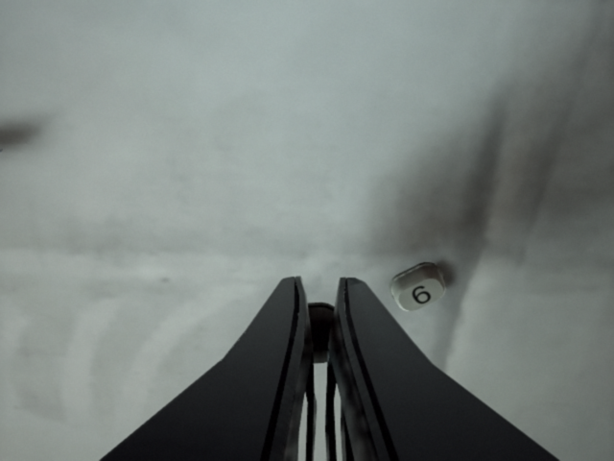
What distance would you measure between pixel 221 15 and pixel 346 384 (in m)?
0.06

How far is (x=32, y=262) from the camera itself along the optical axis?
0.12 m

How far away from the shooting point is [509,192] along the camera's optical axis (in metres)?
0.12

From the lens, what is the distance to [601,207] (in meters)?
0.12

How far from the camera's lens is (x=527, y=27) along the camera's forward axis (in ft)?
0.34

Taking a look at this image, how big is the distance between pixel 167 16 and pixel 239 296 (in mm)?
57

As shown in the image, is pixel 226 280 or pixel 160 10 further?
pixel 226 280

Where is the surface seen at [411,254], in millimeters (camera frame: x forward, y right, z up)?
(125, 21, -5)

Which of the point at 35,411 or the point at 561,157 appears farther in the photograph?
the point at 35,411

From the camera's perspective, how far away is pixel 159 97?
0.346 feet

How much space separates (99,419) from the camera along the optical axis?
144mm

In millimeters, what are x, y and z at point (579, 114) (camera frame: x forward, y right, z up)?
(112, 50, 21)

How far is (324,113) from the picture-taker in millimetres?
109

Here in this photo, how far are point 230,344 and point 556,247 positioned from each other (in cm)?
7.2

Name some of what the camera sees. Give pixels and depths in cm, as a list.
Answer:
- white button (403, 289): 12.4 cm

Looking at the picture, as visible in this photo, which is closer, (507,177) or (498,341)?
(507,177)

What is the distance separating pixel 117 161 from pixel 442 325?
2.98 inches

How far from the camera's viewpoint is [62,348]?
0.435 ft
